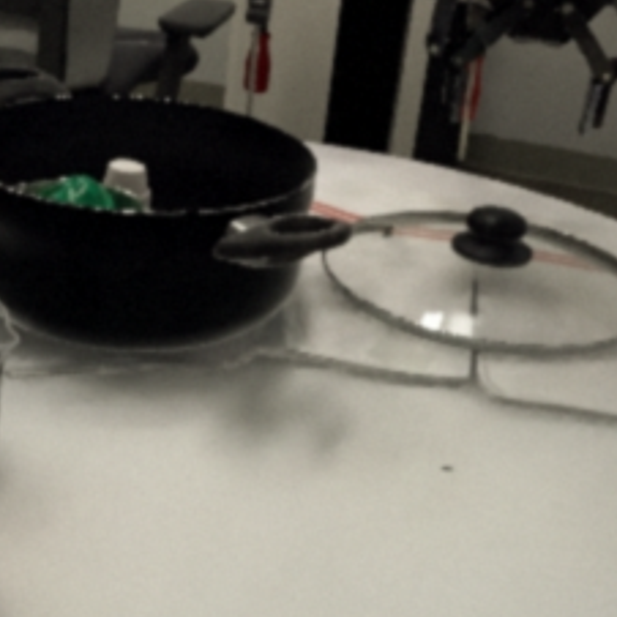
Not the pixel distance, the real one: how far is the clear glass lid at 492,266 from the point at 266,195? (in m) Around 0.171 m
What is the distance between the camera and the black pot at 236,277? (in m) Around 0.800 m
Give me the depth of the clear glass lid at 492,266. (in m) Around 0.934 m
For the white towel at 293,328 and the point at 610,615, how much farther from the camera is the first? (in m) Around 0.221 m
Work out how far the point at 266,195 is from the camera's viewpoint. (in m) Around 0.950 m
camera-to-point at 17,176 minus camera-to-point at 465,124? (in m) Around -0.303 m
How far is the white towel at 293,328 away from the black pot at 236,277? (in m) Around 0.074 m
